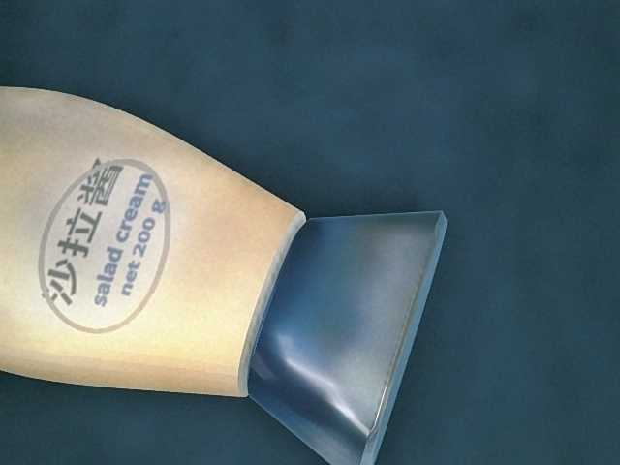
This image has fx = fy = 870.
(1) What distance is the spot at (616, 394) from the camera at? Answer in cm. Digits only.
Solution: 22.7
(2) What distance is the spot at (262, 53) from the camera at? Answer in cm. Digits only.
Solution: 27.3
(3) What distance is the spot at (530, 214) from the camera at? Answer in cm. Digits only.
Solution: 24.7
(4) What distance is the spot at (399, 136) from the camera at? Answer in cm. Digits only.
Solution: 25.9
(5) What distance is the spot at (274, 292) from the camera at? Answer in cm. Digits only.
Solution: 20.7
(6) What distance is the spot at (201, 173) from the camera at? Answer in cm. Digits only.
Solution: 22.1
